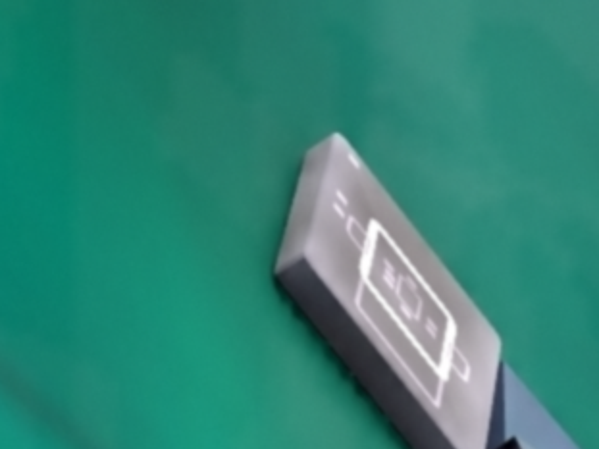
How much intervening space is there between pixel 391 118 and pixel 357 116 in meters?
0.013

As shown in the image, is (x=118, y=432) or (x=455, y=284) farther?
(x=455, y=284)

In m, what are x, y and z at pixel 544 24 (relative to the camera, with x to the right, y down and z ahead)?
(0.038, -0.031, 0.681)

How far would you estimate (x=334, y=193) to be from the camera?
0.536 m

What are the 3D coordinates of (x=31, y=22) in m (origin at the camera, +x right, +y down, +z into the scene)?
(-0.031, -0.023, 0.498)

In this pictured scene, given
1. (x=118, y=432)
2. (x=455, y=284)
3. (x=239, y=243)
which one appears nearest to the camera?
(x=118, y=432)

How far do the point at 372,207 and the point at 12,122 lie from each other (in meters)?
0.080

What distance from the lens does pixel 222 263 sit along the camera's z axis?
19.97 inches

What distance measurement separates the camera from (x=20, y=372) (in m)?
0.442

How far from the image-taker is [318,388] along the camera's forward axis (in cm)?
51.1

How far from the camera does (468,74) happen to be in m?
0.632

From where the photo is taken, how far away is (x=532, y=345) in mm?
588

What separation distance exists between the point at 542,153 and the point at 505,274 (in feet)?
0.165

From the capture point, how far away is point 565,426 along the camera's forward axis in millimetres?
581

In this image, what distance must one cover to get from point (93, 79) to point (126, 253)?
29 millimetres

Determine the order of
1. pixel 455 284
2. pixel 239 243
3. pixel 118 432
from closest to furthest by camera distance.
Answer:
pixel 118 432 < pixel 239 243 < pixel 455 284

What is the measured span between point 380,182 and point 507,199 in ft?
0.154

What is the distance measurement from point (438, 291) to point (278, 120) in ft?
0.097

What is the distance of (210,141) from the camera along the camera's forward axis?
52.6 centimetres

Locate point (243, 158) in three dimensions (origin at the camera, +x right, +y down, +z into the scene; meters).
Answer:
(-0.007, -0.008, 0.532)

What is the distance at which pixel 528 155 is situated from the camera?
0.635 metres
